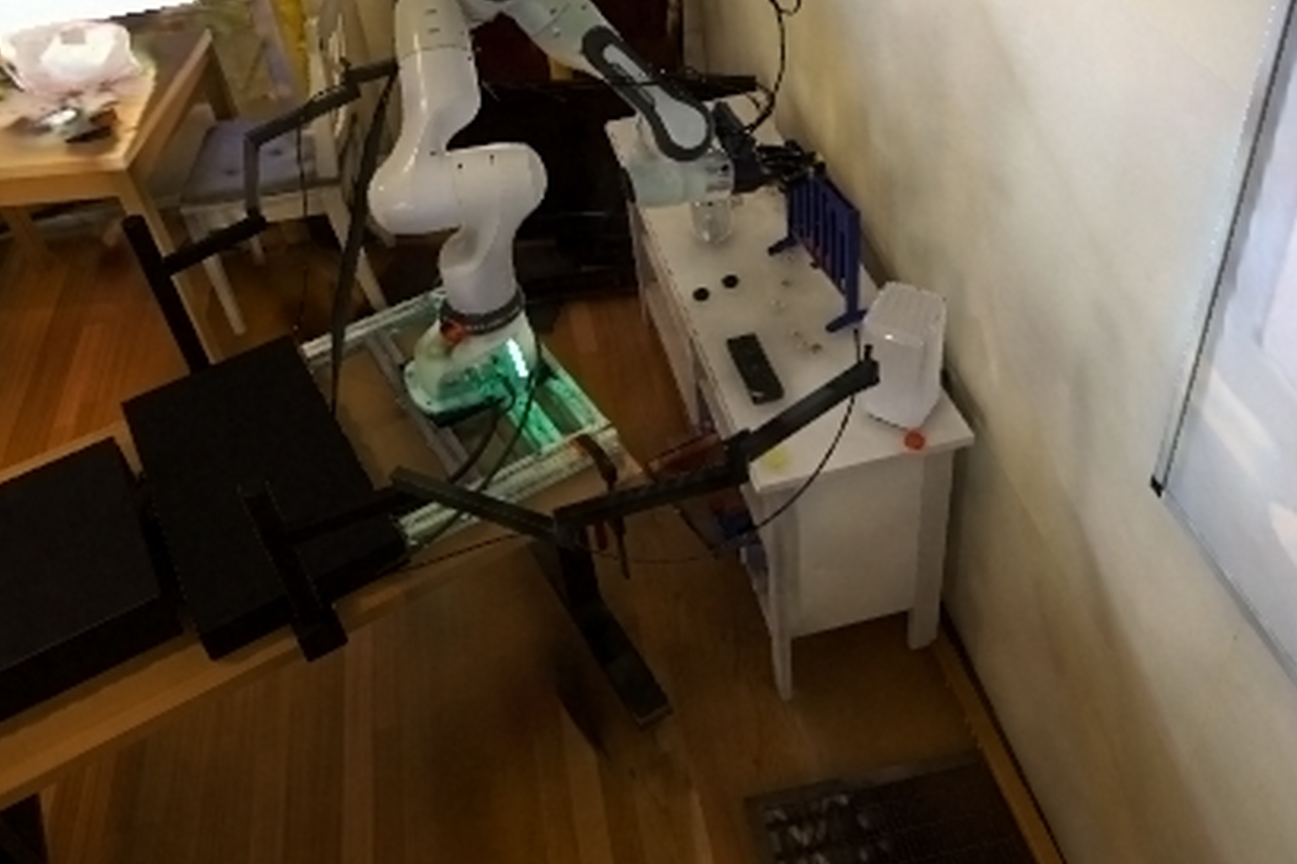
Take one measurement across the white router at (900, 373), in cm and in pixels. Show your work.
Actual size ~ 23.1 cm
Edges: (896, 426), (907, 285)
Size in pixels = sqrt((907 - 896)**2 + (426 - 285)**2) = 141 px
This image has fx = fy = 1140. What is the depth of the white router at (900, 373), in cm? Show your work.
Distance from the camera = focal length * actual size / size in pixels = 1140 * 23.1 / 141 = 186.8 cm
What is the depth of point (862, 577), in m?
2.056
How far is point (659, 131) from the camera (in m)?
1.778
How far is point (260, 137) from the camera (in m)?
2.042
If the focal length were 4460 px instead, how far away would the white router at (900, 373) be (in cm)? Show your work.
Distance from the camera = focal length * actual size / size in pixels = 4460 * 23.1 / 141 = 730.7 cm
